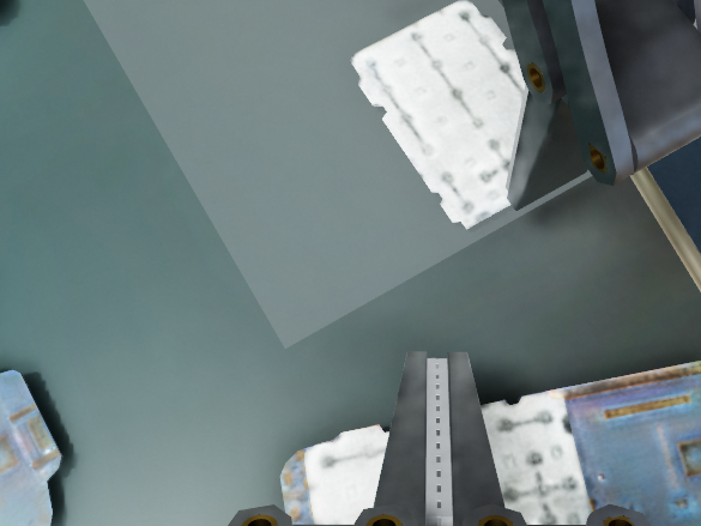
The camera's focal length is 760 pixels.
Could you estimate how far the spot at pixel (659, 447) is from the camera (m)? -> about 0.188 m
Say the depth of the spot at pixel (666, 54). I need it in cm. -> about 13.7 cm
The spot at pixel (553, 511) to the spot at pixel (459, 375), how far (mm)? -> about 50 mm
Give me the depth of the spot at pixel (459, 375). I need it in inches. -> about 6.5 in
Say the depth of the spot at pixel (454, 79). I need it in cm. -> about 24.0 cm
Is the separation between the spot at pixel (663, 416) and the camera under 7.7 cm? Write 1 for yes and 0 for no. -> 0
